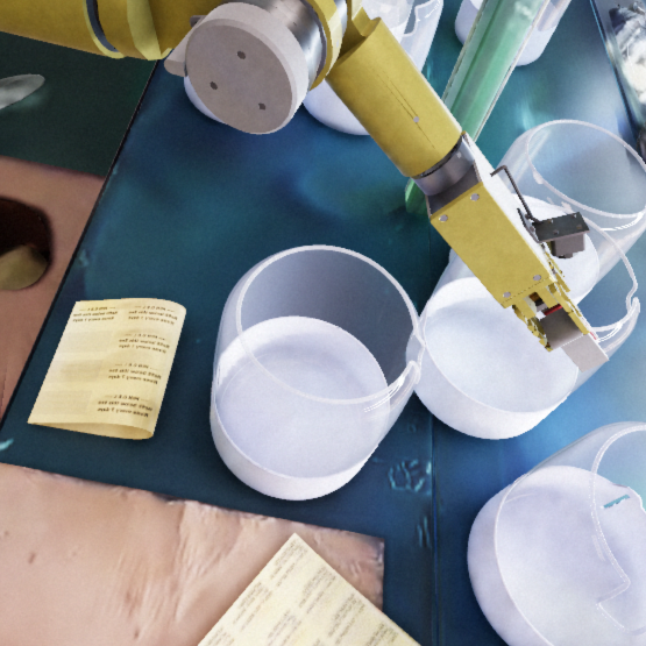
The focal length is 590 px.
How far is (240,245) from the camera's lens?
748mm

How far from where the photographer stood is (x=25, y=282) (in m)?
0.95

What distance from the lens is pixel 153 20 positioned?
34.1 centimetres

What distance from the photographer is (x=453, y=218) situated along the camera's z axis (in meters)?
0.38

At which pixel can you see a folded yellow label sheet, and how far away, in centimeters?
(134, 357), 59.1 centimeters

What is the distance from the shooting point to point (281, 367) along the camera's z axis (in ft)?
2.14

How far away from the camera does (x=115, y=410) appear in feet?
1.82

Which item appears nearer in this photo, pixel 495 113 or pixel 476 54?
pixel 476 54

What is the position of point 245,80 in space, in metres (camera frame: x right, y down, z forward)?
(-0.039, -0.121, 0.296)

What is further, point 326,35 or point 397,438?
point 397,438

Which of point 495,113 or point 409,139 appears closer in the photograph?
point 409,139

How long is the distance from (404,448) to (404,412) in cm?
4.3

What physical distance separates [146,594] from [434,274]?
0.51 metres

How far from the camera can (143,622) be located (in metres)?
0.49

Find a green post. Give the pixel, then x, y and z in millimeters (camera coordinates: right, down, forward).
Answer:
(491, 36), at (177, -301, 631)

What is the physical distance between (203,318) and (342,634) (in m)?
0.36

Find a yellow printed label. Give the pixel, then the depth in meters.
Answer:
(57, 373), 0.593 meters

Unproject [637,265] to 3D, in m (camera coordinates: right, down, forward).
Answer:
(0.457, -0.082, 0.872)

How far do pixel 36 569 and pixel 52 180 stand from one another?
22.53 inches

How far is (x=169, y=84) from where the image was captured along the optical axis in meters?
0.90
